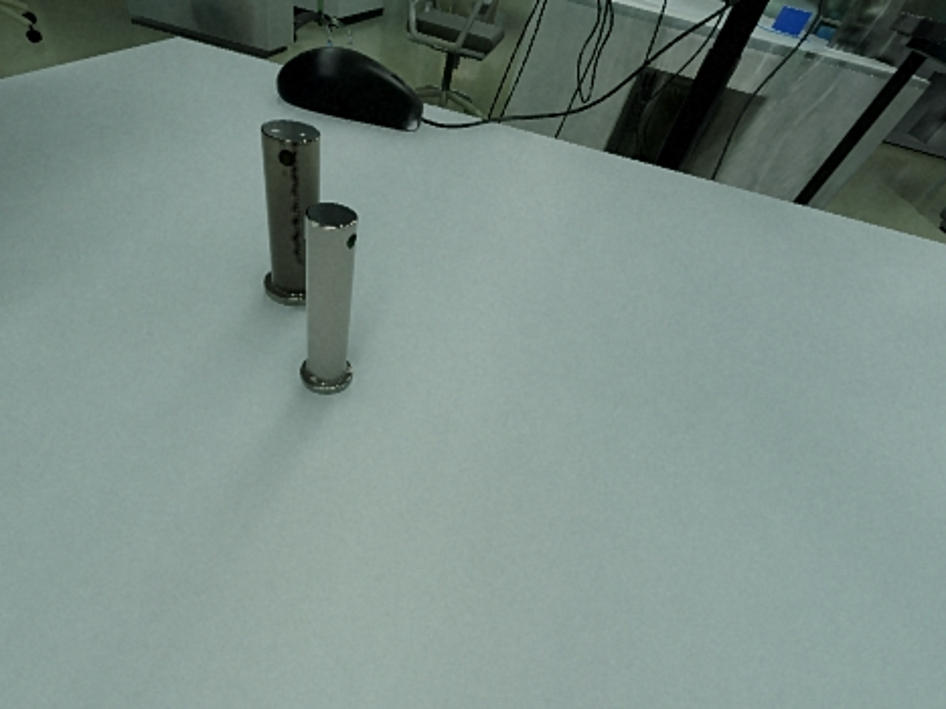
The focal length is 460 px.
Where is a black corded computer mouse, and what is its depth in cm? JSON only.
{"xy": [335, 77], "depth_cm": 34.0}
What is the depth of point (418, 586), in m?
0.125
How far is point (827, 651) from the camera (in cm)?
13.2
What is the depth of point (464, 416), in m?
0.170
